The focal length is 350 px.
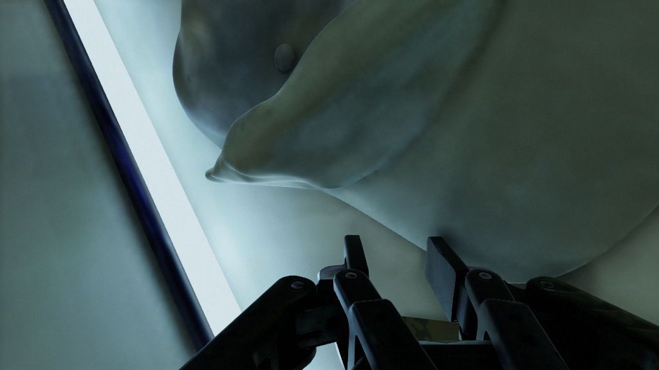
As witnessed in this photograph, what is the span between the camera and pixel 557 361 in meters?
0.075

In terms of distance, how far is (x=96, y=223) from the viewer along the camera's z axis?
277 mm

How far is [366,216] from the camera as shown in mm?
201

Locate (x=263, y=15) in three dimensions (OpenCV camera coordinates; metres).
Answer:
(-0.037, -0.095, 0.195)

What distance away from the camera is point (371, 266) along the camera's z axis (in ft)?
0.673

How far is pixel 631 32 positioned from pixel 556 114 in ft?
0.097

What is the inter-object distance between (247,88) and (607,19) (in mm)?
172

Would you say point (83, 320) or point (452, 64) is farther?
point (83, 320)

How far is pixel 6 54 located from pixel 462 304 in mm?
403

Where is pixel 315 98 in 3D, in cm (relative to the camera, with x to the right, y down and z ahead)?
(-0.5, -3.1, 12.6)

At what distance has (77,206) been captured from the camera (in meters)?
0.275

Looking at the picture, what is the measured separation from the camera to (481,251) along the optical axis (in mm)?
151

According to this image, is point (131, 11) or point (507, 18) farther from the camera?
point (131, 11)

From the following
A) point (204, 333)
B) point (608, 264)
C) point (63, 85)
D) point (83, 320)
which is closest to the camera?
point (608, 264)

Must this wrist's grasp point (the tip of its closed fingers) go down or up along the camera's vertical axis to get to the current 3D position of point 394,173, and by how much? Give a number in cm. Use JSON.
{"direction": "up", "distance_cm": 3.9}

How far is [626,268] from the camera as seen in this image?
5.08 inches

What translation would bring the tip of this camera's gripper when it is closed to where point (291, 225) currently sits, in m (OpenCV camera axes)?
(-0.056, -0.005, 0.076)

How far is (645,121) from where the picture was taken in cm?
10.7

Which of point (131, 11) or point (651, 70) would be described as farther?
point (131, 11)

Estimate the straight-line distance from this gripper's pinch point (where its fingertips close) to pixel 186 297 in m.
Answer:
0.190

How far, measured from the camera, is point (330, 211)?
0.218 metres

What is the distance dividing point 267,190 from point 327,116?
133mm

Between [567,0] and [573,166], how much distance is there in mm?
54

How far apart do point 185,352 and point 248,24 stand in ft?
0.789

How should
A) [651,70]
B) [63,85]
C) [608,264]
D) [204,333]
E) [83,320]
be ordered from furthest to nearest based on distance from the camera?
[63,85], [204,333], [83,320], [608,264], [651,70]

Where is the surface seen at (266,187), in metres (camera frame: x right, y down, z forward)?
(-0.046, 0.002, 0.253)

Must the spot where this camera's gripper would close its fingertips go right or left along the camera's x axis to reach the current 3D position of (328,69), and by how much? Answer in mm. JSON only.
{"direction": "left", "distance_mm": 30}
